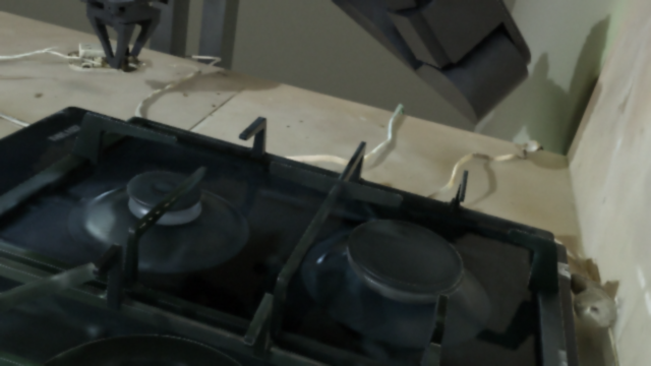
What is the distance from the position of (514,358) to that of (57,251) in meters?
0.343

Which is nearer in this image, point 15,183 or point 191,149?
point 15,183

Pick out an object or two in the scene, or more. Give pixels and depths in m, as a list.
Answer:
- thin cord (527, 145): 0.998 m
- burner cap (399, 258): 0.528 m

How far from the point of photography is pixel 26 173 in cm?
60.5

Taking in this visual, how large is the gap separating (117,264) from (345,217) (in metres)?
0.255

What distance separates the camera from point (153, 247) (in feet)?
1.728

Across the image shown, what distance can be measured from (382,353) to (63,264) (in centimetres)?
23.0

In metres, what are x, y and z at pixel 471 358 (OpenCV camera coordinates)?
(0.103, 0.124, 0.488)

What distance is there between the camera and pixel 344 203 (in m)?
0.664

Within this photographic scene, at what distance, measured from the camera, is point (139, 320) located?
0.454 metres

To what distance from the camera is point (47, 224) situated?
54.0 cm

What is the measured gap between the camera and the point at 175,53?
126.5cm

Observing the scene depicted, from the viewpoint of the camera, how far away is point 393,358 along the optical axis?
47.2 cm

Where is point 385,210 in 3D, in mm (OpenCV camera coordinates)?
(58, 27, 667)

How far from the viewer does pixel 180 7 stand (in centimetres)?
123.4

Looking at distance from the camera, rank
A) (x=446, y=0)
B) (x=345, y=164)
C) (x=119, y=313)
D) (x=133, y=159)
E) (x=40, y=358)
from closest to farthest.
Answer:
(x=40, y=358) < (x=119, y=313) < (x=133, y=159) < (x=446, y=0) < (x=345, y=164)

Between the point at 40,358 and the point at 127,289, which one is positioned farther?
the point at 127,289

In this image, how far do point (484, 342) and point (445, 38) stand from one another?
39.3cm
